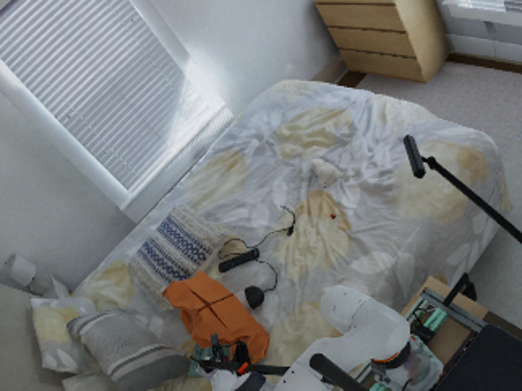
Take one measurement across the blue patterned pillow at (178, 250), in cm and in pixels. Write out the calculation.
True size ≈ 46.2 cm
Edge pixels: (146, 291), (205, 219)
Size in the image = √((205 − 146)² + (291 − 219)²) = 93 px
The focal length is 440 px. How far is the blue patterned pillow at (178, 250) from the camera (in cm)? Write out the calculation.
Depth = focal length × true size ÷ size in the image = 440 × 46.2 ÷ 93 = 218.6 cm
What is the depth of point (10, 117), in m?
2.33
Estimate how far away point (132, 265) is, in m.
2.21
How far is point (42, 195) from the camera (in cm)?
258.8
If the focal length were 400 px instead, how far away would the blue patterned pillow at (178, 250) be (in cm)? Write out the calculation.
Depth = focal length × true size ÷ size in the image = 400 × 46.2 ÷ 93 = 198.7 cm
